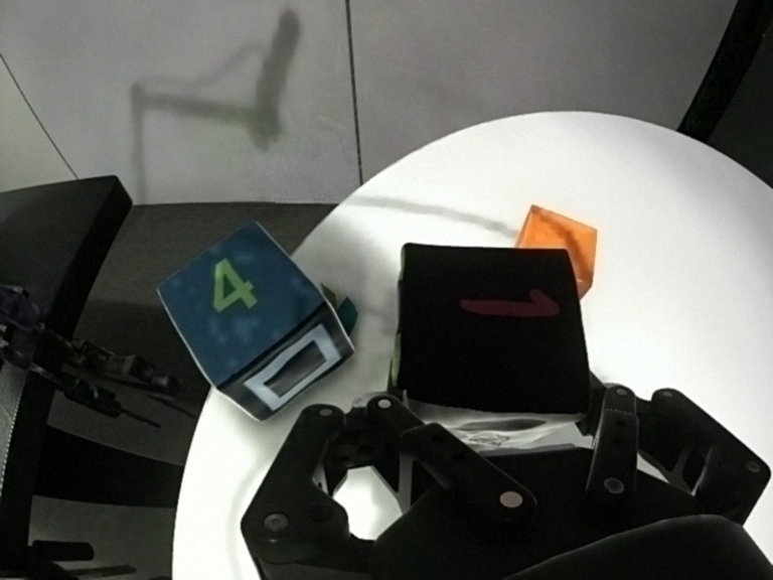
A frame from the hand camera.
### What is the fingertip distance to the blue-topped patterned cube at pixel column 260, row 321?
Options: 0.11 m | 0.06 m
0.11 m

